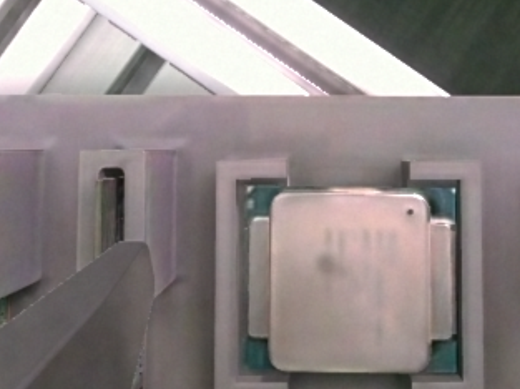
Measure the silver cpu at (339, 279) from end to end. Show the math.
Real span ≈ 5.2 cm
Edges: (242, 279), (454, 279)
Apparent span = 454 - 242 = 212 px
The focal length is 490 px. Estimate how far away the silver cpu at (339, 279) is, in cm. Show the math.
Depth = focal length × real span / apparent span = 490 × 5.2 / 212 = 12.0 cm
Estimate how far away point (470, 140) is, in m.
0.135
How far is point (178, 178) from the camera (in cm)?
13.4
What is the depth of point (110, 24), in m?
0.143
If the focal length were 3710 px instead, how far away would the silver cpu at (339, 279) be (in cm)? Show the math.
Depth = focal length × real span / apparent span = 3710 × 5.2 / 212 = 91.0 cm
